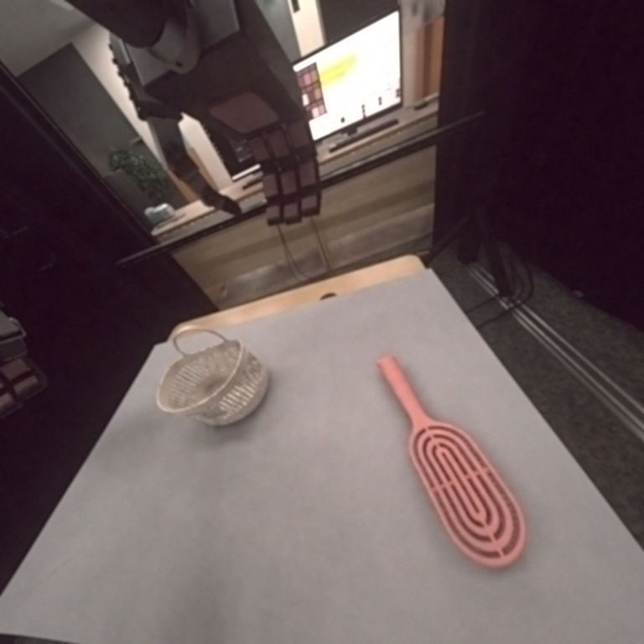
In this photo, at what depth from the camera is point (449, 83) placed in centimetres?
80.7

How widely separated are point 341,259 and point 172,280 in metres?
1.322

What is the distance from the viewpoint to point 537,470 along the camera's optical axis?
0.220 meters

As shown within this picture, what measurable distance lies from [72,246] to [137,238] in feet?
0.861

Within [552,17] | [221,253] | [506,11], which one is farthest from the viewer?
[221,253]

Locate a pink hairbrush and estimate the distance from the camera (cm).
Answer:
[407,396], 28.1 cm

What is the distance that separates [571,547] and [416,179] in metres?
1.699

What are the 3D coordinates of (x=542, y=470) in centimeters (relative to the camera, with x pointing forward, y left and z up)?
(21.8, -23.9, -16.1)

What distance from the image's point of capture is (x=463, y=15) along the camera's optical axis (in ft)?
2.298

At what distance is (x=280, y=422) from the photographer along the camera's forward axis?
34.6 cm

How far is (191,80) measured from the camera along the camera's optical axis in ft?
0.568

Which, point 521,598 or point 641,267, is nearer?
point 521,598

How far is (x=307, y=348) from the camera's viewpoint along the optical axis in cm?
43.0

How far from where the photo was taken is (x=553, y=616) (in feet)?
0.548

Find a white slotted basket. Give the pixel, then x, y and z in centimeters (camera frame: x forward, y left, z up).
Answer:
(215,380), at (44.1, 23.2, -12.7)

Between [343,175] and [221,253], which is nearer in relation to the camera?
[343,175]

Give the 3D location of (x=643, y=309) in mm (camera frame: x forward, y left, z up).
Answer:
(763, -1216, 49)

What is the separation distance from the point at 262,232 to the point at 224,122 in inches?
53.84

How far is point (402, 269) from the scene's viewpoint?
524mm
